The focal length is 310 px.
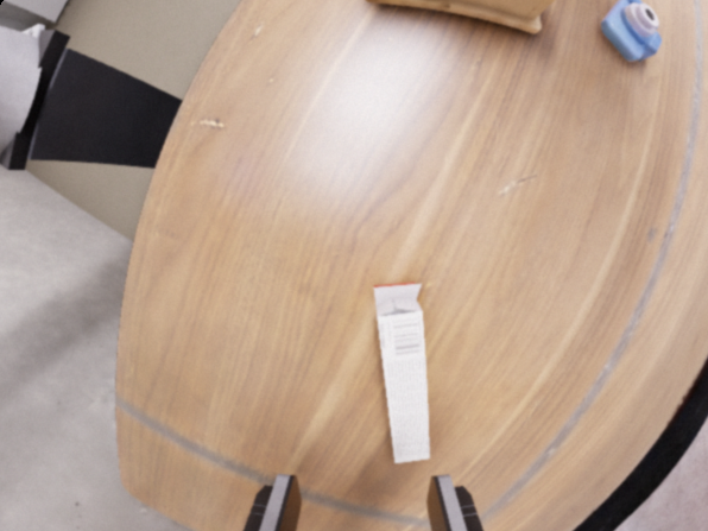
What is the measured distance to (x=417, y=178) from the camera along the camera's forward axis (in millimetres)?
218

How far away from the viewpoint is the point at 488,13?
178 mm

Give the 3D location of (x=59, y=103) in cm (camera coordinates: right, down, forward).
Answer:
(-36.3, -20.2, 23.0)

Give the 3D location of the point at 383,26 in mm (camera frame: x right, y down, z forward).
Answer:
(20, -185, 194)

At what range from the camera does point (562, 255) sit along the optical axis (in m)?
0.22

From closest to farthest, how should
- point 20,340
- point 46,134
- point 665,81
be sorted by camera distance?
point 665,81 < point 46,134 < point 20,340

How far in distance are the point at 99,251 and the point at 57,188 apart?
709mm

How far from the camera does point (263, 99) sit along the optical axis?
8.24 inches

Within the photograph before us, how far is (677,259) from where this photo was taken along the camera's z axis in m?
0.22

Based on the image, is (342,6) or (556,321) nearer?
(342,6)

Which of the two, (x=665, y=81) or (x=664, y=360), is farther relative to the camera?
(x=664, y=360)

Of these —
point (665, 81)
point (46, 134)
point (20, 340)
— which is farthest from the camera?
point (20, 340)

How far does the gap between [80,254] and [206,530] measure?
0.99 metres

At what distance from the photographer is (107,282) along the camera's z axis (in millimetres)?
794

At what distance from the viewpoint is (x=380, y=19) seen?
7.60 inches

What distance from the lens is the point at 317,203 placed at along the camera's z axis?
0.22m

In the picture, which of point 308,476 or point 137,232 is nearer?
point 137,232

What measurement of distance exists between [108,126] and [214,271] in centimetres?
34.6

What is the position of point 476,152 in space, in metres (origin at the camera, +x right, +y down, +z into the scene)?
(0.090, -0.085, 0.212)

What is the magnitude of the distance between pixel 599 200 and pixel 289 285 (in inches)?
10.78

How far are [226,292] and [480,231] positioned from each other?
0.671 feet

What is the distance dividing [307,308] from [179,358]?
0.453 feet

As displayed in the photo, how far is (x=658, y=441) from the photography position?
0.910 feet
